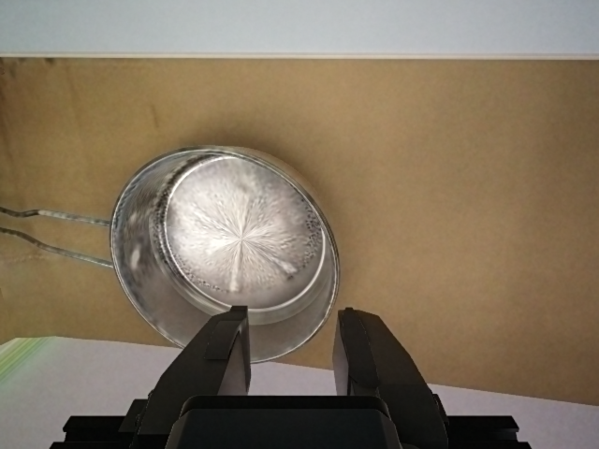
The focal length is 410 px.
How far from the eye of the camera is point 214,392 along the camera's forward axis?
8.4 cm

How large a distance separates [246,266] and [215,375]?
0.104 m

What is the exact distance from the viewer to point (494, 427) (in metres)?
0.087

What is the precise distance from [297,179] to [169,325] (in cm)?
8.9

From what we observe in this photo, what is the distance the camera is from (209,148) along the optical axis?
144mm

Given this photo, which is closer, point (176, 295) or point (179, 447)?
point (179, 447)

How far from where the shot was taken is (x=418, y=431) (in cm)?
7.6

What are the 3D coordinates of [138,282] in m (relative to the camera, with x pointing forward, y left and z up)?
(0.179, 0.071, -0.026)

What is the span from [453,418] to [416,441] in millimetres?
19

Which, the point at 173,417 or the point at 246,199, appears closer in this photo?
the point at 173,417

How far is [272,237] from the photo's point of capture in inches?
7.22

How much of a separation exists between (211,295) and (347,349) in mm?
115

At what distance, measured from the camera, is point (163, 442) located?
0.075 metres

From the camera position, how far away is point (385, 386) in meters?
0.086

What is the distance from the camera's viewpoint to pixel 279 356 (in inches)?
6.73

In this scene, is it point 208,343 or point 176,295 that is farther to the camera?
point 176,295

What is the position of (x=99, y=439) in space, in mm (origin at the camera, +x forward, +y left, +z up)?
(88, 43, -46)

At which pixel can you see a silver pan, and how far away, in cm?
[251,229], 18.4 cm
